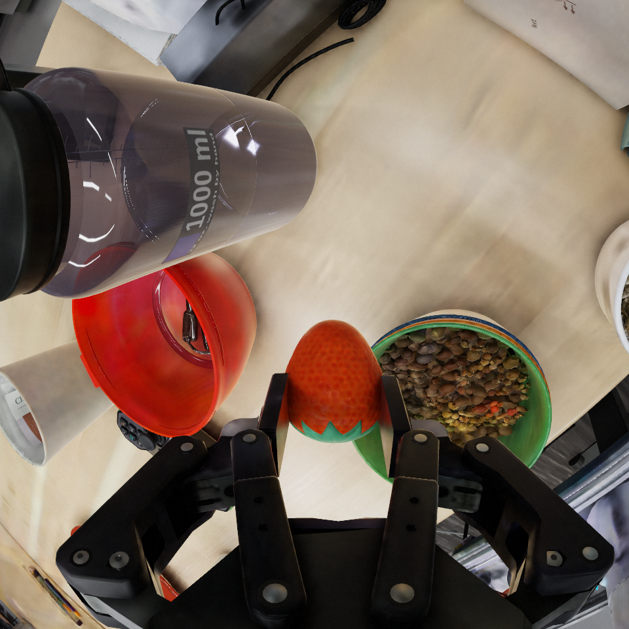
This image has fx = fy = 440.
Distance from the fingertips to the white cup @ <54, 371>: 298 mm.
